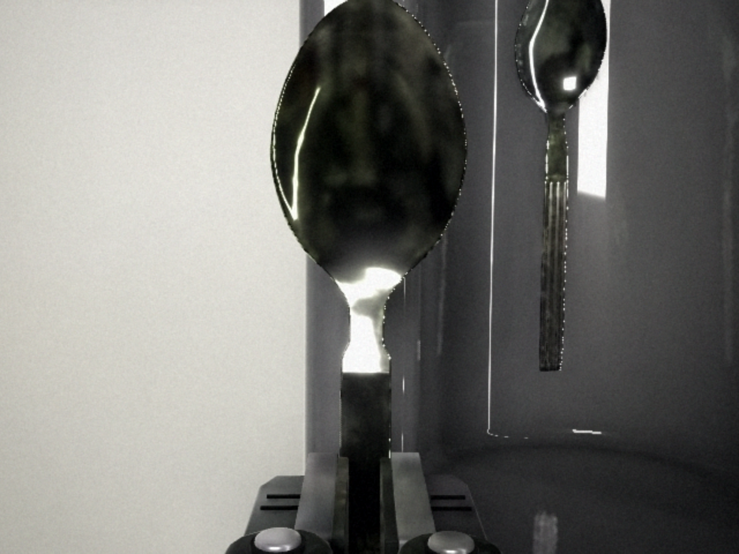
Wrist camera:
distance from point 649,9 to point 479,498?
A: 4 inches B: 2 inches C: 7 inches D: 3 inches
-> C
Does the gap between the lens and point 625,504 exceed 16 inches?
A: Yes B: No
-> B
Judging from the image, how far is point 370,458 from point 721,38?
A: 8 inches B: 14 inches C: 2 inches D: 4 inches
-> A
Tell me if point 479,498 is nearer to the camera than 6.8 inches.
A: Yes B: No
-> B
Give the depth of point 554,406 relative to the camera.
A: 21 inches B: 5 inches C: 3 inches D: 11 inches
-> D
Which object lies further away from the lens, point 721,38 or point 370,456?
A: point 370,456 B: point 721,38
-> B
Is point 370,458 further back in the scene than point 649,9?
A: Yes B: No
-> B
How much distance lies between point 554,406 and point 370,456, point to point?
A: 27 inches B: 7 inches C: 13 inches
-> B
